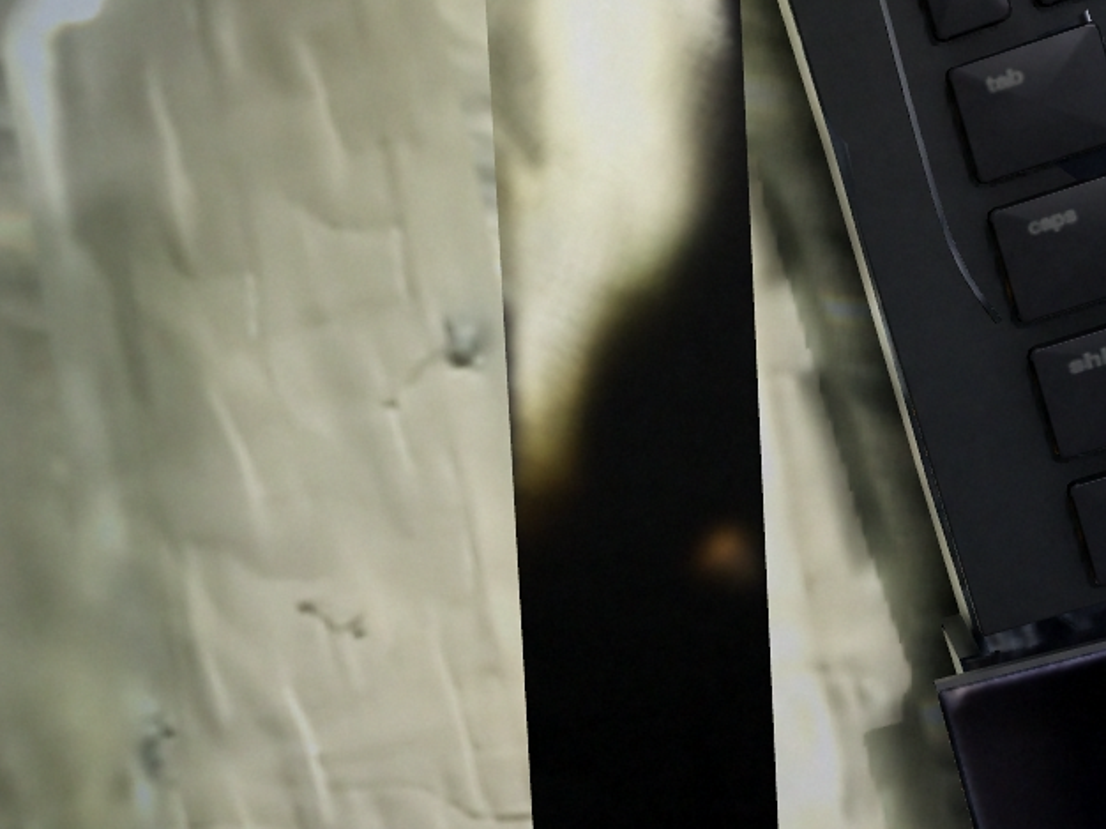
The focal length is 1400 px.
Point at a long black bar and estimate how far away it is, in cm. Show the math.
Position in the image: (663, 349)
Edges: (508, 410), (757, 398)
Size in pixels = sqrt((757 - 508)**2 + (410 - 398)**2) = 249 px
Physical size ~ 1.6 cm
Depth = focal length * physical size / size in pixels = 1400 * 1.6 / 249 = 9.0 cm
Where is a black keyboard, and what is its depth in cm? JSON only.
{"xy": [1030, 513], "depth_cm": 19.9}
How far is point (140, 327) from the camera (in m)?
0.224
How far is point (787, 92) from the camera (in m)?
0.213
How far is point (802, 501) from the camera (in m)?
0.220
